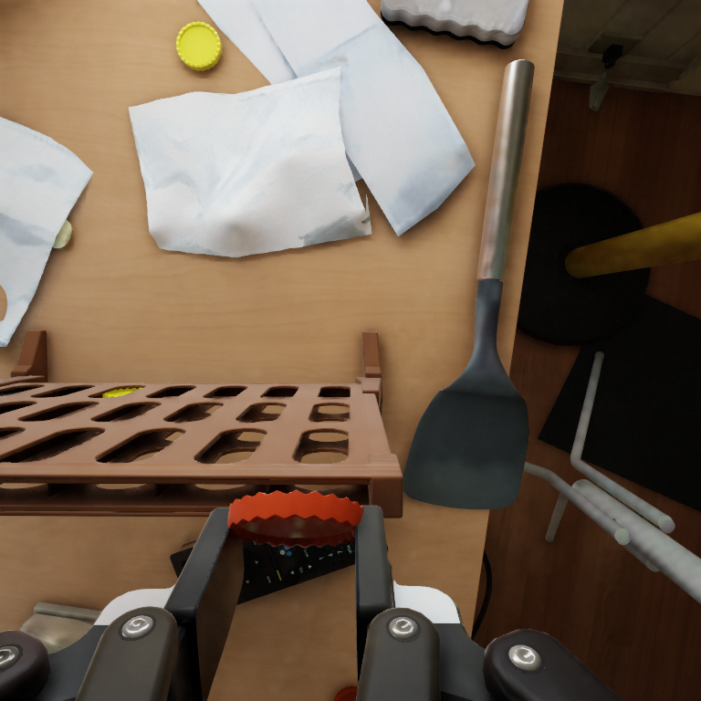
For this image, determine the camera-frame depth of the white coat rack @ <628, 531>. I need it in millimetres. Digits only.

631

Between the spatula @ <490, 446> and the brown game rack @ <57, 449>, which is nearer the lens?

brown game rack

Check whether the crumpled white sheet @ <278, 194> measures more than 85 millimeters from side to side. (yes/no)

yes

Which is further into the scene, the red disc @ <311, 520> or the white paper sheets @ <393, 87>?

white paper sheets

